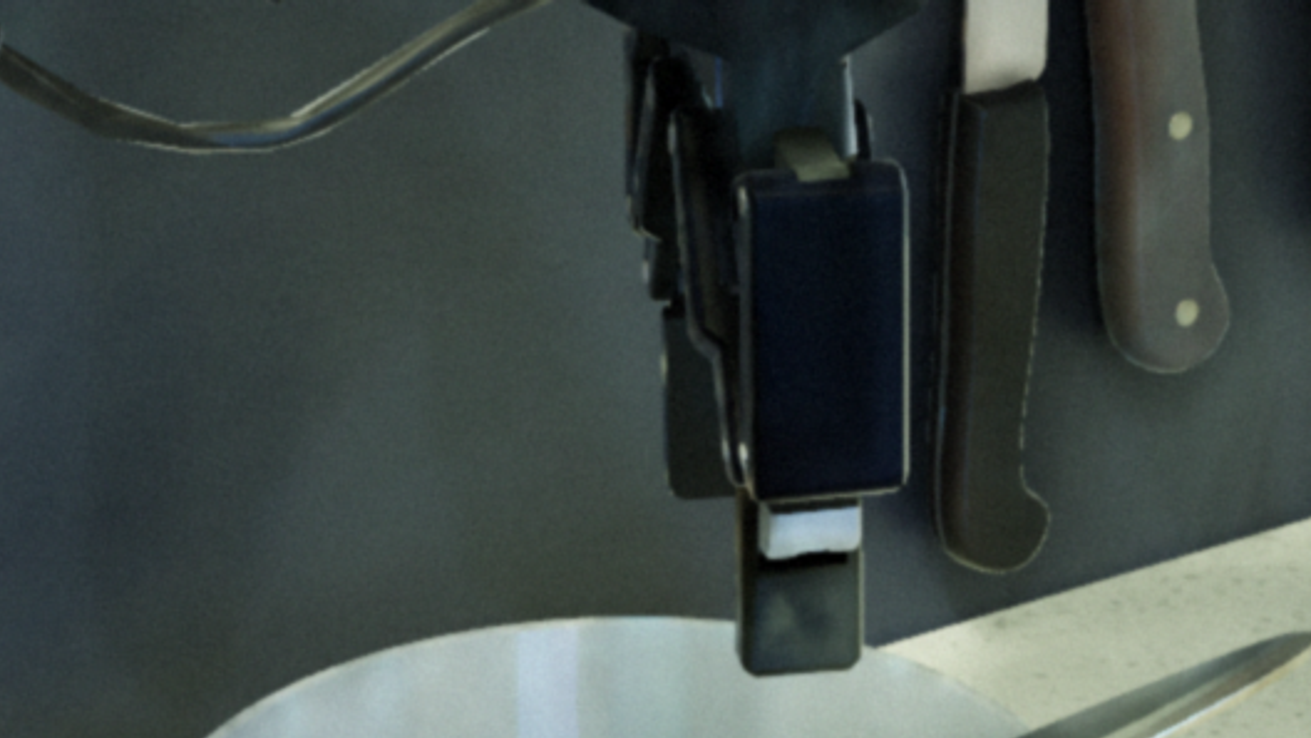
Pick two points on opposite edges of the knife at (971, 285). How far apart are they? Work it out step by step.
Actual size ≈ 2.3 cm
Edge pixels: (933, 285), (1040, 285)
Apparent size = 1040 - 933 = 107 px
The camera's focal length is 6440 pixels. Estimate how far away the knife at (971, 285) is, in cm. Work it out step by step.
Distance = focal length × actual size / apparent size = 6440 × 2.3 / 107 = 138.4 cm
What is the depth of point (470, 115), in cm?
133.6
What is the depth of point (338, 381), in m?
1.340
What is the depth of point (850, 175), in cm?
110.1
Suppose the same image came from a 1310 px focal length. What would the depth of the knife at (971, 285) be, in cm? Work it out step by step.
Distance = focal length × actual size / apparent size = 1310 × 2.3 / 107 = 28.2 cm
